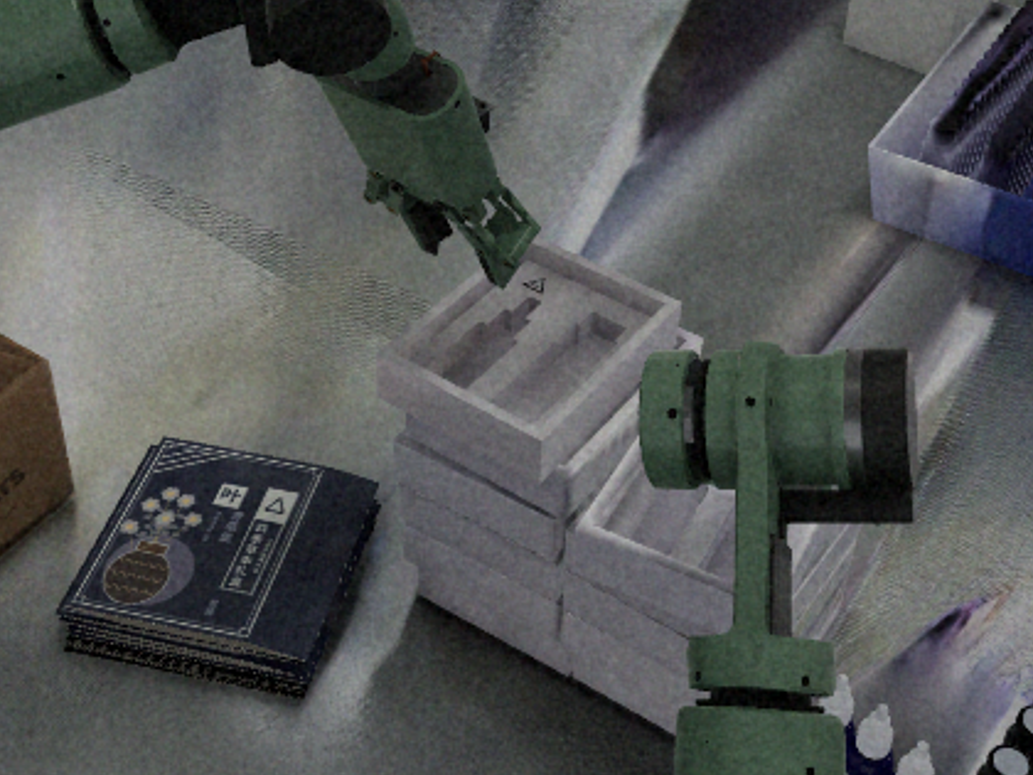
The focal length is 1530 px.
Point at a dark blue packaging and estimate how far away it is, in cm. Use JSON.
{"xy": [271, 559], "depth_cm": 110.8}
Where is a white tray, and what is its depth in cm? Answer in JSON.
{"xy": [559, 357], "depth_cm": 107.2}
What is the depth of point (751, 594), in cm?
56.7
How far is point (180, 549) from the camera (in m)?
1.112
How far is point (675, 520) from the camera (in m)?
1.006
